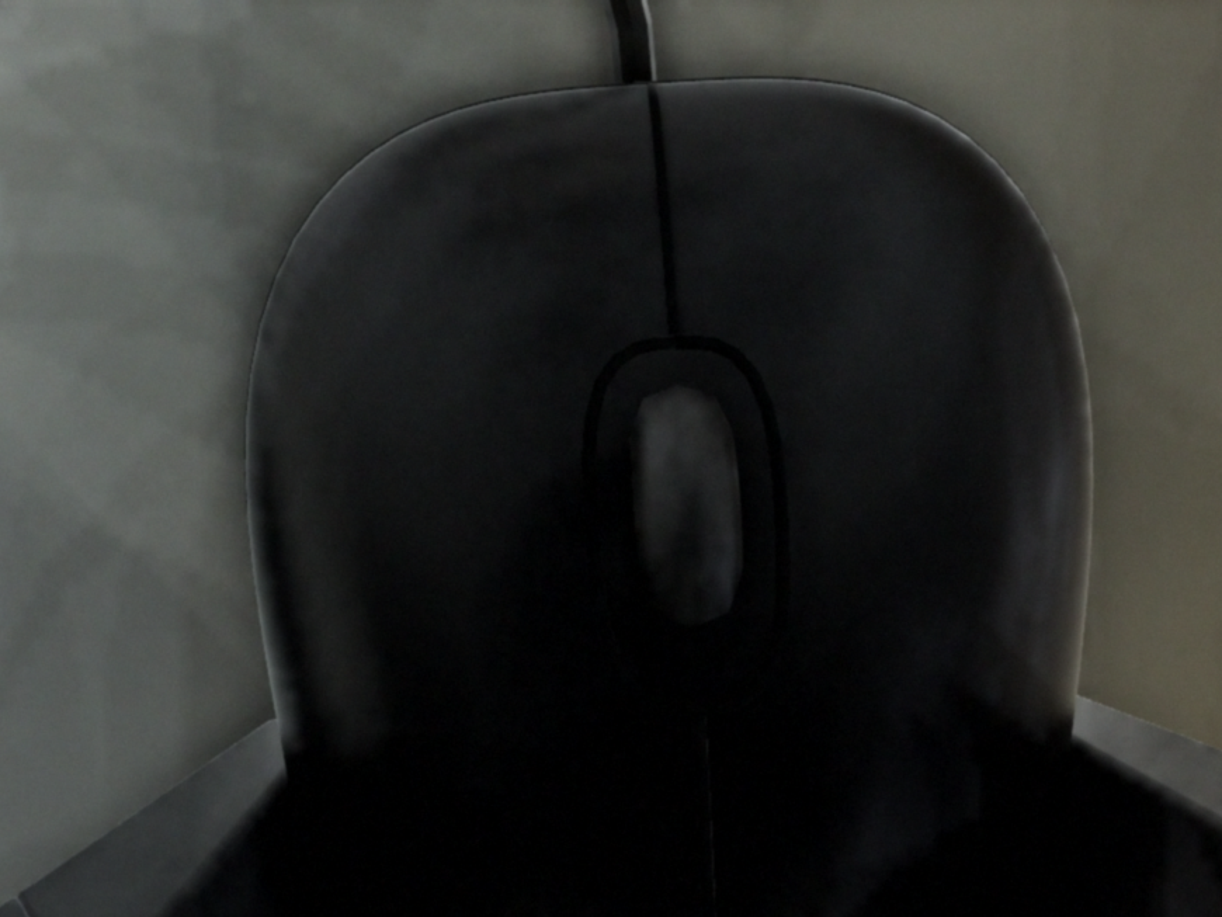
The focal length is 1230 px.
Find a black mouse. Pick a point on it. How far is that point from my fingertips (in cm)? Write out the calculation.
Where the fingertips would meet: pixel (628, 759), depth: about 10.8 cm
Black mouse: pixel (687, 347), depth: about 7.7 cm
Ahead = object depth - fingertip depth = 7.7 - 10.8 = -3.1 cm
Right of the fingertips: about 0.1 cm
Down from the fingertips: about -3.2 cm
Total distance = sqrt(ahead^2 + right^2 + down^2) = sqrt((-3.1)^2 + 0.1^2 + (-3.2)^2) = 4.5 cm
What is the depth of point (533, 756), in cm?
7.7
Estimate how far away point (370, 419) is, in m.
0.079
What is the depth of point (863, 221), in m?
0.078
